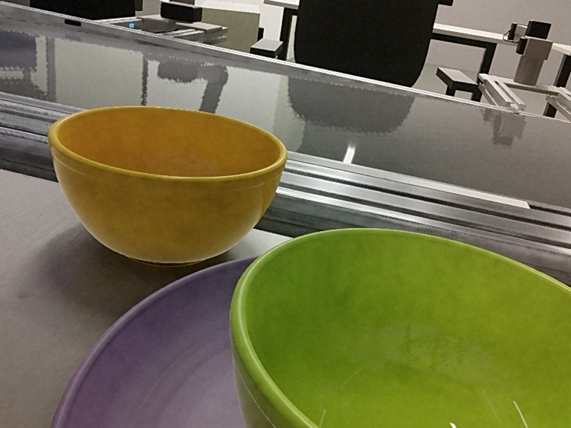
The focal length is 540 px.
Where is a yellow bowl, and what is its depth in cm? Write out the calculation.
Pixel: (198, 200)
Endpoints: (56, 174), (272, 198)
Span in pixels = sqrt((272 - 56)^2 + (198 - 174)^2) = 217 px
Actual span: about 9.4 cm
Distance = focal length * actual span / span in pixels = 540 * 9.4 / 217 = 23.4 cm
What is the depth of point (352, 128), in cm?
57.2
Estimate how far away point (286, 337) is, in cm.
17.2
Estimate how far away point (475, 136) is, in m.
0.62
